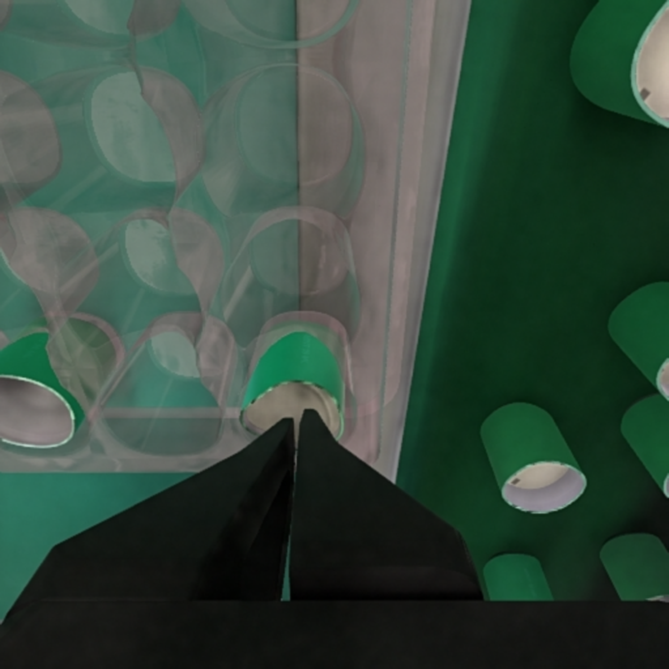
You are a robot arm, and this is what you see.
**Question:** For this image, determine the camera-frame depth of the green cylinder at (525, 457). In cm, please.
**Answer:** From where the picture was taken, the green cylinder at (525, 457) is about 17.0 cm away.

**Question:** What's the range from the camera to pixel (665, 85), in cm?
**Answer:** The range from the camera to pixel (665, 85) is 11.0 cm.

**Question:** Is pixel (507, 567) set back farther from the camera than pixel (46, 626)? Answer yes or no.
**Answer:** yes

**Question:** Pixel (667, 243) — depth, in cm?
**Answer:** Relative to the camera, pixel (667, 243) sits at a depth of 15.9 cm.

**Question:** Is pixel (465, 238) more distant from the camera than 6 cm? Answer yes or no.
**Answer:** yes

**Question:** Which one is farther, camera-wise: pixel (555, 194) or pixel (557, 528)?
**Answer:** Out of pixel (555, 194) and pixel (557, 528), the one further from the camera is pixel (557, 528).

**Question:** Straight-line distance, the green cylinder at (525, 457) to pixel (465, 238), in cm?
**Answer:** The green cylinder at (525, 457) and pixel (465, 238) sit about 8.3 cm from each other.

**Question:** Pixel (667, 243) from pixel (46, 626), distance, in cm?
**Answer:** distance from pixel (667, 243) to pixel (46, 626) is roughly 19.1 cm

